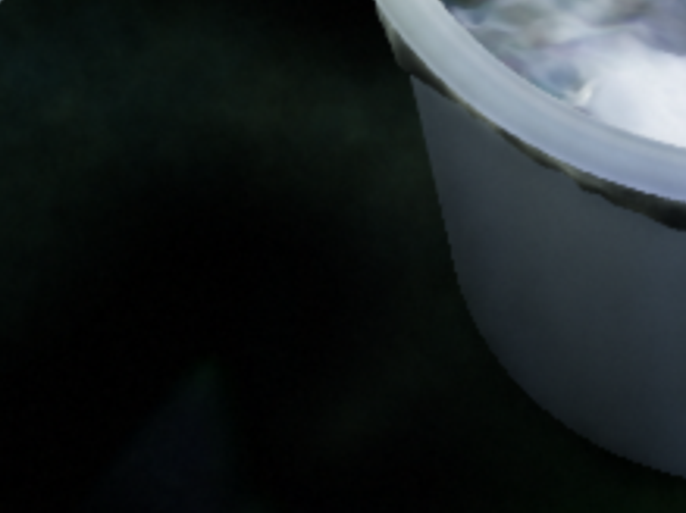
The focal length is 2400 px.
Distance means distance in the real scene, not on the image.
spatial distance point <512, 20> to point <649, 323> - 3.9 inches.
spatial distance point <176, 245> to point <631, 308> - 9.6 inches.
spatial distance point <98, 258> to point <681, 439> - 9.4 inches.
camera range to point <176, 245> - 36.0 inches.
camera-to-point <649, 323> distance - 28.6 inches.
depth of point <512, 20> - 28.2 inches.
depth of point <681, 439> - 32.1 inches.
